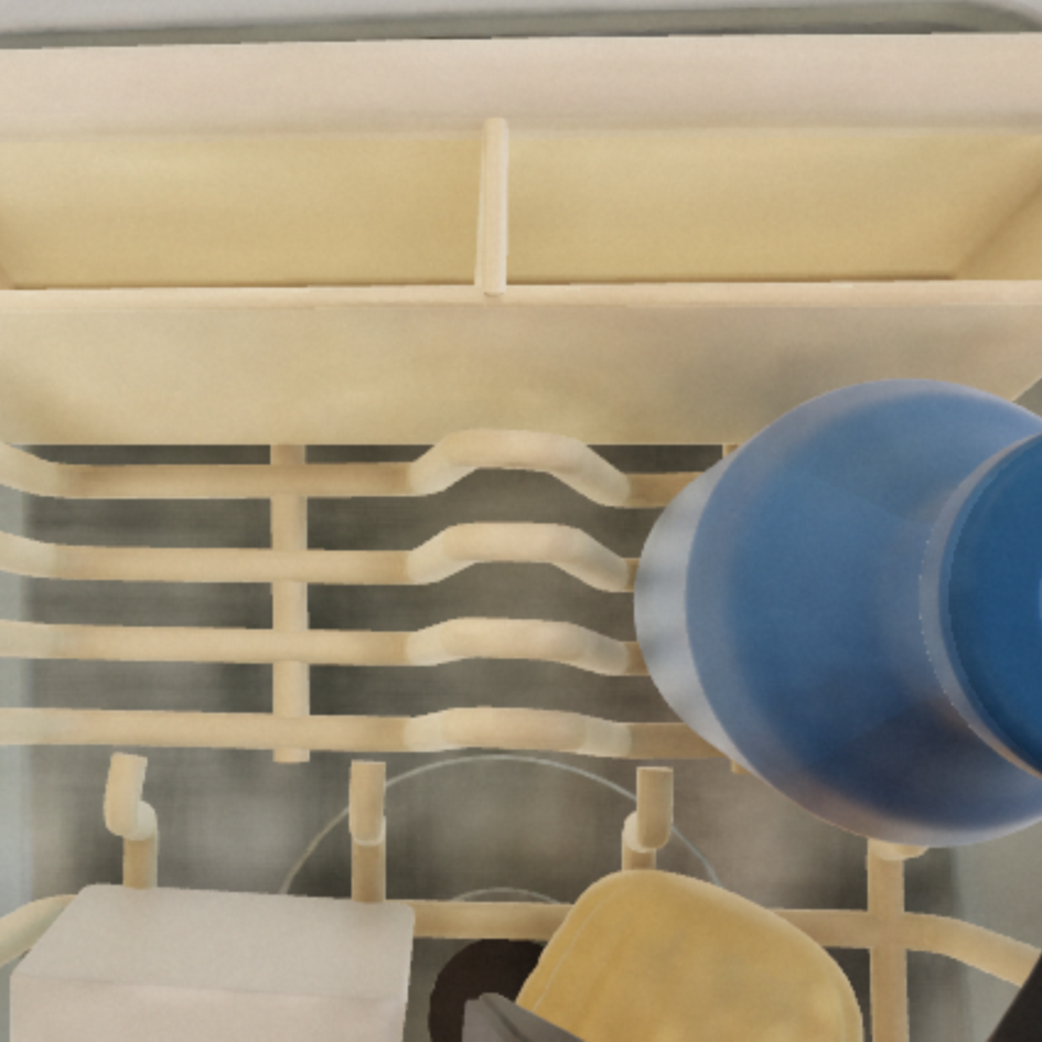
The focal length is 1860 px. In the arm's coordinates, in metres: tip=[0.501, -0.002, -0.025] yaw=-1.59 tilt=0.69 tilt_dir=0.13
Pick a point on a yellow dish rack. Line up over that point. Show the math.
Yellow dish rack: at (740, 170)
Where the gripper would land: (220, 1014)
Gap right in the picture: about 0.048 m
Gap up in the picture: about 0.074 m
Picture right, in the arm's axes = (cos(yaw), sin(yaw)) = (cos(-1.59), sin(-1.59)) = (-0.019, -1.000)
Picture up, in the arm's axes = (-sin(yaw), cos(yaw)) = (1.000, -0.019)
Move = gap right * picture right + gap up * picture up = 0.048 * (-0.019, -1.000) + 0.074 * (1.000, -0.019) = (0.073, -0.049) m
New position = tip + move = (0.501, -0.002) + (0.073, -0.049) = (0.574, -0.051) m
Length of the move = sqrt(0.073^2 + (-0.049)^2) = 0.088 m
Lined up to begin with (within 0.02 m)? 0.088 >= 0.02, so no
